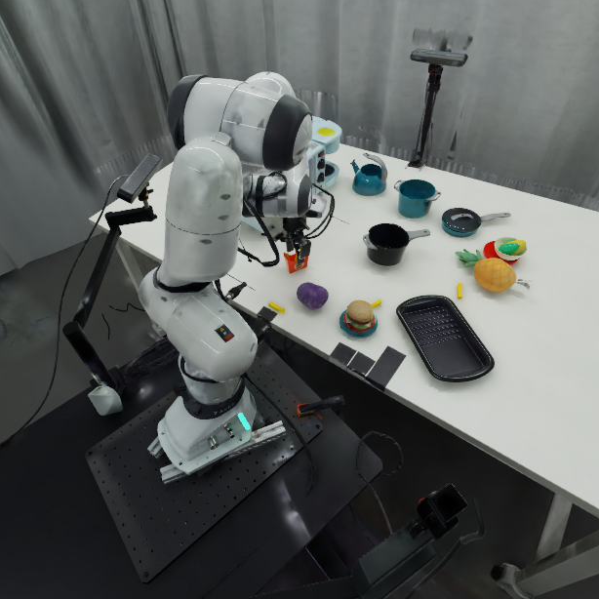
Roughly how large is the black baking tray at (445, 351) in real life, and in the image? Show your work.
Real span ≈ 25.3 cm
Edge pixels: (415, 296), (471, 380)
Span in pixels = √((471 − 415)² + (380 − 296)²) = 101 px
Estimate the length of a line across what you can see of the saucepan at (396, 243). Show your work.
Real span ≈ 12.3 cm
Edge pixels: (396, 224), (396, 264)
Span in pixels = 264 − 224 = 40 px
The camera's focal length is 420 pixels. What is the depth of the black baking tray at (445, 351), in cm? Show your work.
Distance = focal length × real span ÷ span in pixels = 420 × 25.3 ÷ 101 = 105.2 cm
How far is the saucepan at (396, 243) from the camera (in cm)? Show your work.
Distance = focal length × real span ÷ span in pixels = 420 × 12.3 ÷ 40 = 129.2 cm
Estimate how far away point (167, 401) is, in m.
1.008
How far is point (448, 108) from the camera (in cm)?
159.1
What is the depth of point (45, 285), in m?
2.527
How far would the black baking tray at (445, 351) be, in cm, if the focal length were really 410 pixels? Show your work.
Distance = focal length × real span ÷ span in pixels = 410 × 25.3 ÷ 101 = 102.7 cm
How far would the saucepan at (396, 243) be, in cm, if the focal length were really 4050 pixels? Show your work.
Distance = focal length × real span ÷ span in pixels = 4050 × 12.3 ÷ 40 = 1245.4 cm
